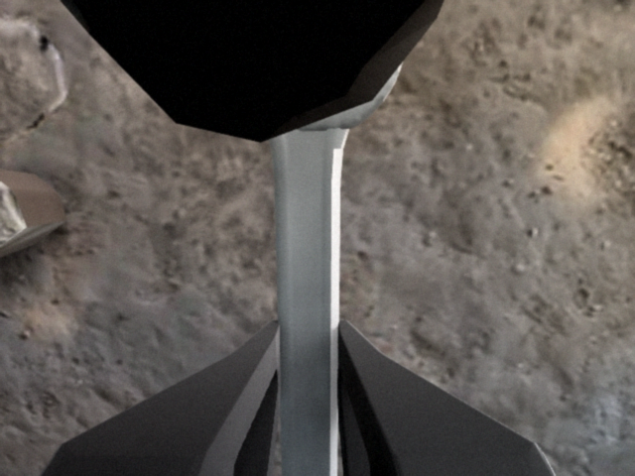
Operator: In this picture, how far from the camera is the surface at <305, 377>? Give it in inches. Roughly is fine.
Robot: 5
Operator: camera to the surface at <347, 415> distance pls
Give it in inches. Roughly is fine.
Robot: 4
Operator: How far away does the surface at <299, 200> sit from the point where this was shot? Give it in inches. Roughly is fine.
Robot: 4
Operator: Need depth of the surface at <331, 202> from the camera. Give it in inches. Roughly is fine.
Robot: 4
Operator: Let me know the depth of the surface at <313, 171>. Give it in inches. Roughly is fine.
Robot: 4
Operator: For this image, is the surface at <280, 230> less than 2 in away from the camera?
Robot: no
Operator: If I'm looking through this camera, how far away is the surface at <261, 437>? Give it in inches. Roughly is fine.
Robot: 4
